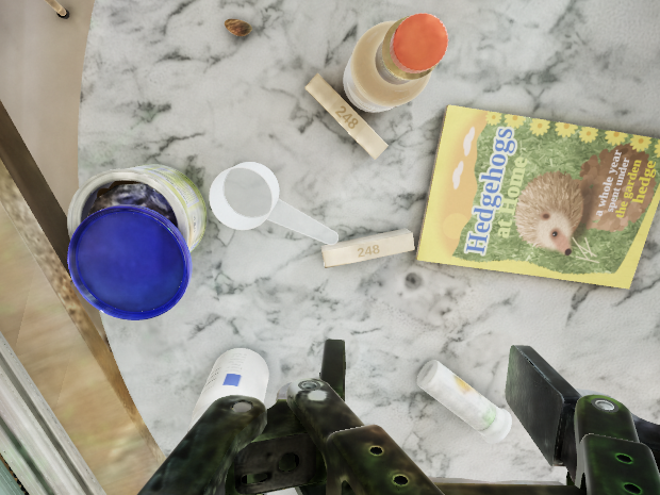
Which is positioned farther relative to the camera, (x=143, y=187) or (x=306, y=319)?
(x=306, y=319)

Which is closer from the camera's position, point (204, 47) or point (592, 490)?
point (592, 490)

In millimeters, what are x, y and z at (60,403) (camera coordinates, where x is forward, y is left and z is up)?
(460, 271, -157)

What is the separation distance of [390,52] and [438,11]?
18.2 cm

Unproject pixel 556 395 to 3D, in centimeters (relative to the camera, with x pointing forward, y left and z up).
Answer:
(12.6, -6.3, -4.1)

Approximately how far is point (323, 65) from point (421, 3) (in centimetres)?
8.7

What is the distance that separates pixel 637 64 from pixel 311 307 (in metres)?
0.331

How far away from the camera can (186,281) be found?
33.2cm

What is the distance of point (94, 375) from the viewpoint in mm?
452

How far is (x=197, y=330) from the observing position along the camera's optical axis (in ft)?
1.357

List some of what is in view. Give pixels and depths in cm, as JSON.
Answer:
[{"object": "small clear cup", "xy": [249, 208], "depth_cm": 38.4}, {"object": "block", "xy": [364, 131], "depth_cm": 34.8}, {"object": "bottle", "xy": [369, 84], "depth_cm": 26.6}, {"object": "small white tube", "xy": [445, 384], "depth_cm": 40.0}, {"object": "blue lid", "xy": [128, 250], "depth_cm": 32.9}]

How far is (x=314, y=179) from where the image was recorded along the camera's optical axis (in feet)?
1.251

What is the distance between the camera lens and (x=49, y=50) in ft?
3.410

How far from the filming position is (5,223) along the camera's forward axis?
0.413 meters

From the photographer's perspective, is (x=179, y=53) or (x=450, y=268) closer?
(x=179, y=53)

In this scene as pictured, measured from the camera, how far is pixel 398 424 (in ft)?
1.450

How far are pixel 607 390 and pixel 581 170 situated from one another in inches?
8.55

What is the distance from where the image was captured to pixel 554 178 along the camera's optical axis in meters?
0.376
